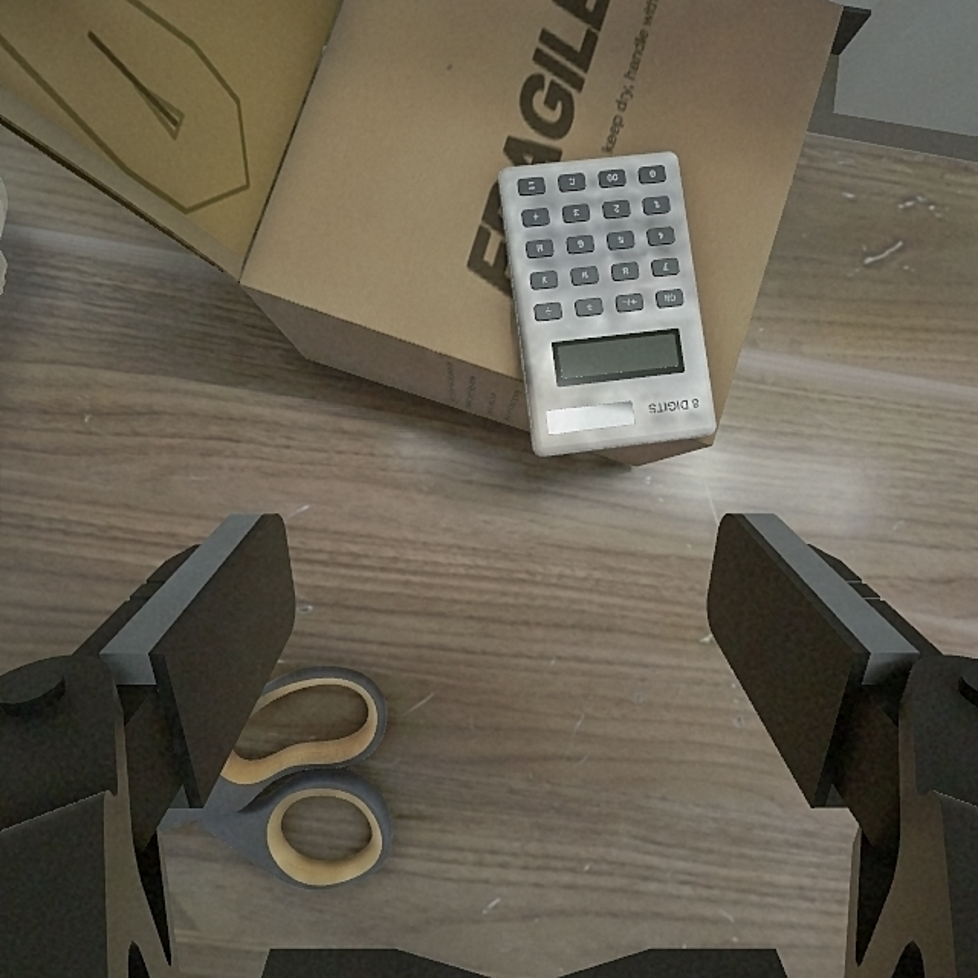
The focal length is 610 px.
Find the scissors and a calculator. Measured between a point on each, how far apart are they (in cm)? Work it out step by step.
Scissors: pixel (255, 822), depth ≈ 24.2 cm
Calculator: pixel (615, 223), depth ≈ 17.9 cm
Offset in the image plane ≈ 24.8 cm
Depth offset = 24.2 - 17.9 = 6.3 cm
Straight-line distance = sqrt(offset in the image plane^2 + depth offset^2) = sqrt(24.8^2 + 6.3^2) = 25.6 cm
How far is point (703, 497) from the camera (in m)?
0.270
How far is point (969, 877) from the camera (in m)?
0.034
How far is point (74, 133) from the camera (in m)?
0.136
